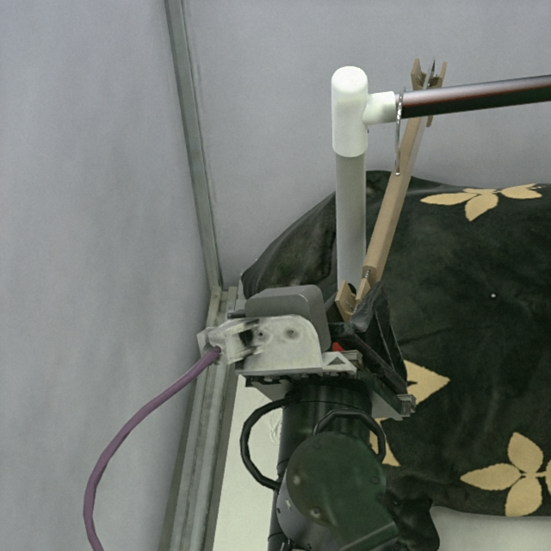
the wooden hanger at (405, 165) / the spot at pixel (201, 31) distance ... 17.3 in.
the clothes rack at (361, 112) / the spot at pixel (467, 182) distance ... 22.5 in.
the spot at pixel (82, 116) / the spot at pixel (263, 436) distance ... 19.4 in.
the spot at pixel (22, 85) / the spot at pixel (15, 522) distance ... 11.6 in.
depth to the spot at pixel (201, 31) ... 55.4 in.
